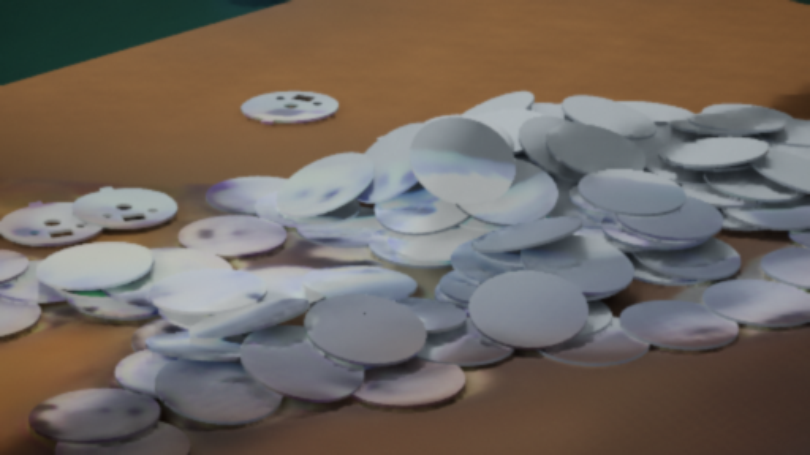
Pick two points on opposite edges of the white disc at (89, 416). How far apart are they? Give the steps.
Real span ≈ 5.4 cm
Endpoints: (28, 416), (159, 416)
Apparent span = 159 − 28 = 131 px
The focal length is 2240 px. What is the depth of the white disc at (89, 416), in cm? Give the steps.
Distance from the camera = focal length × real span ÷ apparent span = 2240 × 5.4 ÷ 131 = 92.3 cm
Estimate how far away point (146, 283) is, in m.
1.027
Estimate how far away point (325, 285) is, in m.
1.038
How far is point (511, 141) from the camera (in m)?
1.143
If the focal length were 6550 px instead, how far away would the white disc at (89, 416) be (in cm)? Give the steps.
Distance from the camera = focal length × real span ÷ apparent span = 6550 × 5.4 ÷ 131 = 270.0 cm
